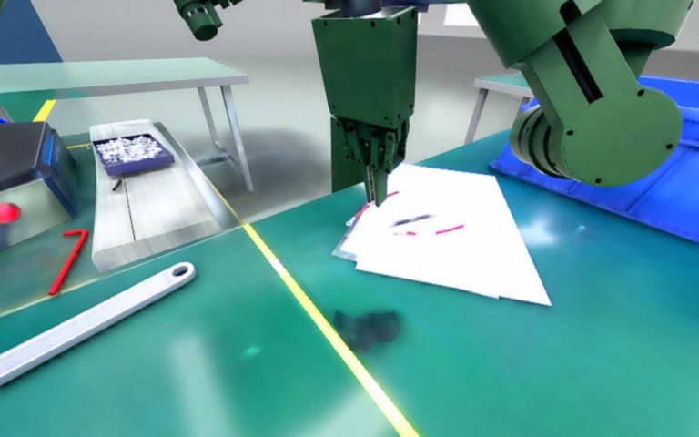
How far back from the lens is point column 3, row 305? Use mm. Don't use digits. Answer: two hundred seventy-eight millimetres
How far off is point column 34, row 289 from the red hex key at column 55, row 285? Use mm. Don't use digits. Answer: twenty-six millimetres
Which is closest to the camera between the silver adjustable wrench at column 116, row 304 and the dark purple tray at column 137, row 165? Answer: the silver adjustable wrench
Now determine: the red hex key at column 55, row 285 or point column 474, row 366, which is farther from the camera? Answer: the red hex key at column 55, row 285
